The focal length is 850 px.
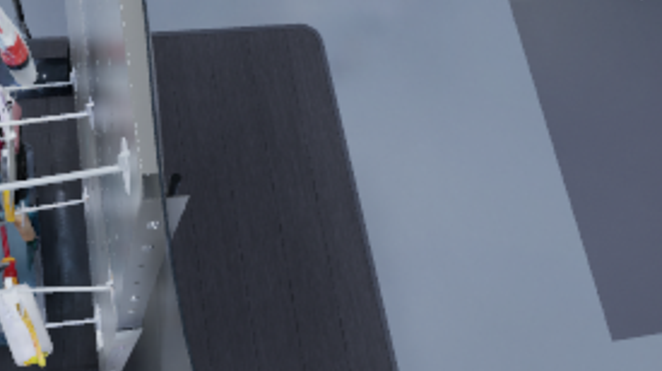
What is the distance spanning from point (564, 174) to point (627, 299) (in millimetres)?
396

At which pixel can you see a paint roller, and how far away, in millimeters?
[27, 350], 885 millimeters

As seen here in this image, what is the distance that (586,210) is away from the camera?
2.642 metres

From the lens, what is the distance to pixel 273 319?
1511 mm

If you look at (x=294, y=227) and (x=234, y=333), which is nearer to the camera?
(x=234, y=333)

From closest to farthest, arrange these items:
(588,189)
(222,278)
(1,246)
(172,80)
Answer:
1. (1,246)
2. (222,278)
3. (172,80)
4. (588,189)

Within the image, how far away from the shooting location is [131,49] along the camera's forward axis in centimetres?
44.0

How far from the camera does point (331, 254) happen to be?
5.196ft

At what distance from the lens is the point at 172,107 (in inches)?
62.66

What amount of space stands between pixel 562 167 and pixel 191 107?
144.0 cm

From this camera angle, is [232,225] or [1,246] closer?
[1,246]

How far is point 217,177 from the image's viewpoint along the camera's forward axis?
1571 millimetres

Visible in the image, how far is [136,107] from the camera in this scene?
430 mm

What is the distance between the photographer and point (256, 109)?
164.0 centimetres

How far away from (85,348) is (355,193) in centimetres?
57.3

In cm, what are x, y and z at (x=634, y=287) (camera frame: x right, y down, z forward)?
(86.7, 29.1, 259.6)

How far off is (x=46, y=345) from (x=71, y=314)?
0.533 metres

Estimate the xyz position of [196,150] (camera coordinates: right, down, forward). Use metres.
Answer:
(-0.253, -0.065, 1.576)
